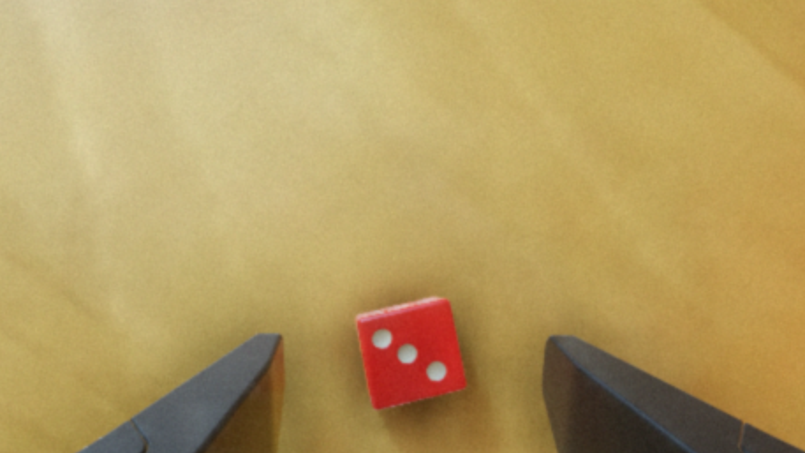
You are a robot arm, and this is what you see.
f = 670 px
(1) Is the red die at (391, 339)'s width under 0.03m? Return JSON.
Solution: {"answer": true}
